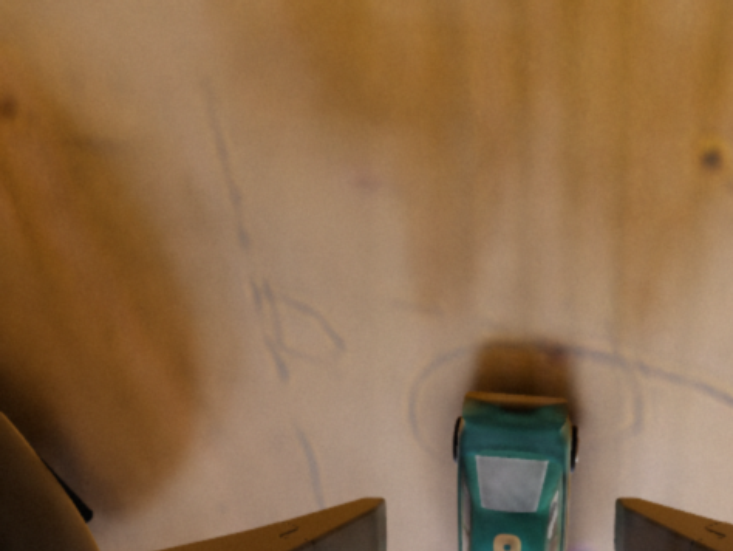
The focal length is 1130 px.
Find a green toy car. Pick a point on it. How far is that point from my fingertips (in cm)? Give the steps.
Where the fingertips would meet: at (500, 516), depth ≈ 21.0 cm
Green toy car: at (538, 462), depth ≈ 22.3 cm
Ahead = object depth − fingertip depth = 22.3 − 21.0 = 1.3 cm
Right of the fingertips ≈ 0.8 cm
Down from the fingertips ≈ -0.8 cm
Distance = √(ahead² + right² + down²) = √(1.3² + 0.8² + (-0.8)²) = 1.7 cm
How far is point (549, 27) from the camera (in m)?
0.187
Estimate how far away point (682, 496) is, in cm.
24.4
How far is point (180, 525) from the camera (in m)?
0.268
